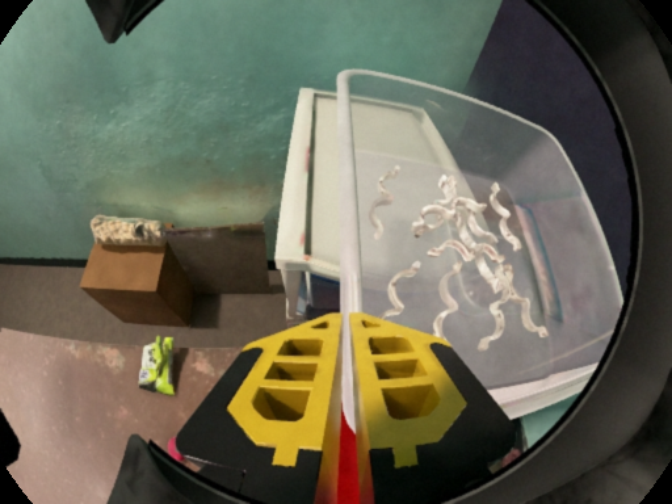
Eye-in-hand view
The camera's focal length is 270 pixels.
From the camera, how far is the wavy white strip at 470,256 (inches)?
7.9 inches
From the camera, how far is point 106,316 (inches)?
36.2 inches
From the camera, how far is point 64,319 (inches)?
33.0 inches
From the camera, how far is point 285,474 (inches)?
1.1 inches
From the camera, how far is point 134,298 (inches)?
29.1 inches
